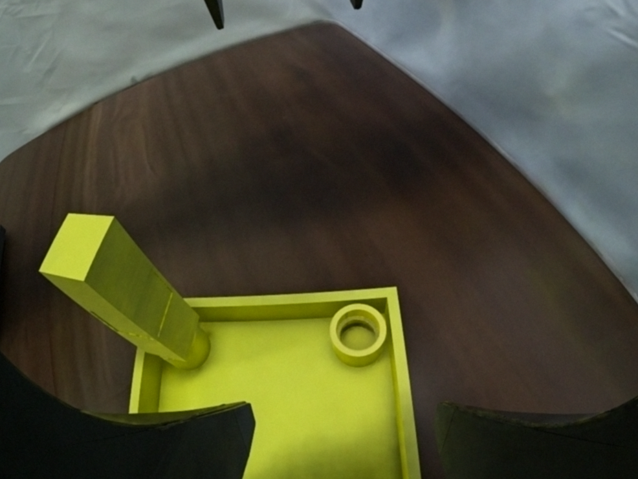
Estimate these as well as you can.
(1) what depth is the spot at pixel <73, 419> at
(in cm) Leave out the unit.
Solution: 3.6
(2) Work out how far the spot at pixel <163, 417> is from the camera's viewpoint. (in cm) Leave out the unit.
Solution: 6.5
(3) The yellow table leg at <90, 276> — depth? (in cm) Leave out the unit.
Solution: 11.9
(4) which is deeper the spot at pixel <131, 108> or the spot at pixel <57, 357>
Solution: spot at pixel <131, 108>
(5) How much depth separates the spot at pixel <98, 307> from the spot at pixel <362, 46>? (in cm) Leave out the unit.
Solution: 30.7
(6) From where this photo was taken, how far away is the spot at pixel <330, 171>? (in cm) Leave out the unit.
Solution: 31.3
